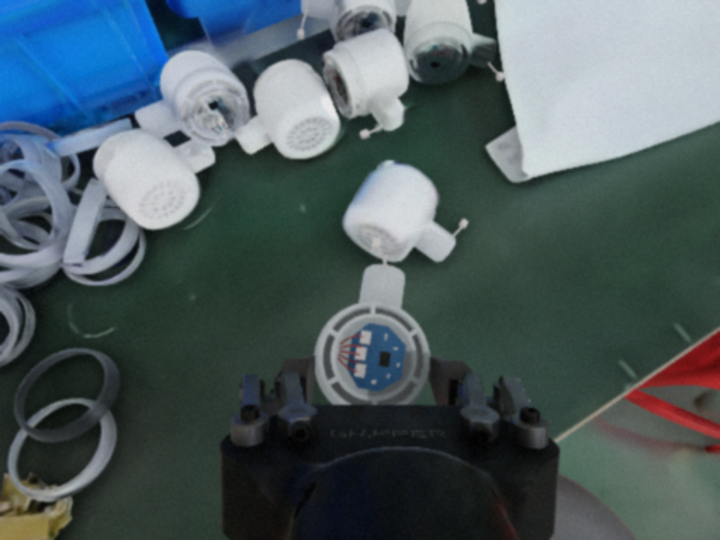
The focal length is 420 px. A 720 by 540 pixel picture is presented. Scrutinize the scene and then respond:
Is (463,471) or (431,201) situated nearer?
(463,471)

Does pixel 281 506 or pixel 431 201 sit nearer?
pixel 281 506

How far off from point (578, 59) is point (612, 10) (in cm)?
7.6

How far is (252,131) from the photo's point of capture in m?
0.338

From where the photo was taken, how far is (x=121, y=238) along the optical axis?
1.005ft

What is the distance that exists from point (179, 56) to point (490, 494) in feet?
1.165

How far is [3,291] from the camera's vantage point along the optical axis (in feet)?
0.971

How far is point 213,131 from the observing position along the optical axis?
0.337 metres

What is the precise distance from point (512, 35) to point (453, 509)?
0.446 meters

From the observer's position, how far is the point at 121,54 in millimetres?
334

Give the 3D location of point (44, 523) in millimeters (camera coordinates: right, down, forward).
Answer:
(-191, 153, 256)

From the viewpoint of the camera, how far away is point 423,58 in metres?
0.363

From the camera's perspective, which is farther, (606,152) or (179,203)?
(606,152)

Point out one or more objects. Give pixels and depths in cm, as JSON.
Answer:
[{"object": "white housing", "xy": [391, 360], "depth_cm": 20.7}]

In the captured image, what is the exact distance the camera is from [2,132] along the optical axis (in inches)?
13.00

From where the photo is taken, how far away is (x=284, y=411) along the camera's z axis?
0.120 metres

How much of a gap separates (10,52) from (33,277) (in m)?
0.155

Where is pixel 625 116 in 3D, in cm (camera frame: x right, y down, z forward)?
(23.8, -13.8, 37.9)
